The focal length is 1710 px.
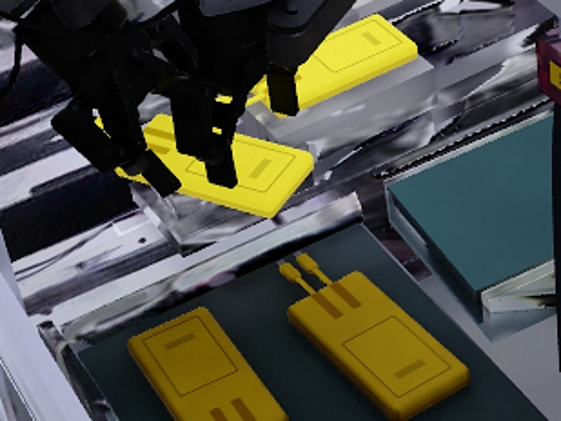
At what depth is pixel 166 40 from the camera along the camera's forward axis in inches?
53.08

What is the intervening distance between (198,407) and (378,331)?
14.6cm

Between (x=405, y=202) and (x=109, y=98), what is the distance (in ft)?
0.873

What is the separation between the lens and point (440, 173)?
4.638ft

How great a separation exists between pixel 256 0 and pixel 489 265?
335 mm

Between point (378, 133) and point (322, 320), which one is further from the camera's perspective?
point (378, 133)

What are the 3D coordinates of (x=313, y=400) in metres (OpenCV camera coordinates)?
(0.024, 0.138, 1.244)

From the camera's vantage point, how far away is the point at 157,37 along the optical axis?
1.328 m

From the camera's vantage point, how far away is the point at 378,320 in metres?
1.274

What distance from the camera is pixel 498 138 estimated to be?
4.719ft

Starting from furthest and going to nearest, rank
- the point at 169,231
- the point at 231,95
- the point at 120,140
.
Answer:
the point at 169,231, the point at 120,140, the point at 231,95

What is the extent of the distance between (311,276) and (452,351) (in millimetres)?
142

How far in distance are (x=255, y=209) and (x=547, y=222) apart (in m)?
0.243

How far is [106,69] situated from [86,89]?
25 millimetres

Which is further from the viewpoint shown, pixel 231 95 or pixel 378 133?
pixel 378 133

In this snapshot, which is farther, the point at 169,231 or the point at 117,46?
the point at 169,231

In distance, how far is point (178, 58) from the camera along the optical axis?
1355 millimetres

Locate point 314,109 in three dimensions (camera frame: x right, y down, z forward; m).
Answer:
(0.030, -0.087, 1.482)

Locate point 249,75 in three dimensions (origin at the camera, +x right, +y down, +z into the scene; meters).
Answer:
(-0.022, -0.095, 1.208)

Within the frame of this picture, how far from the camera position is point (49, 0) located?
125.2 centimetres

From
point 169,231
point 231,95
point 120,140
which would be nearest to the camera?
point 231,95

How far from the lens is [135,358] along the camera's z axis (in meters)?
1.286

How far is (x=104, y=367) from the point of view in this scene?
1.299 metres
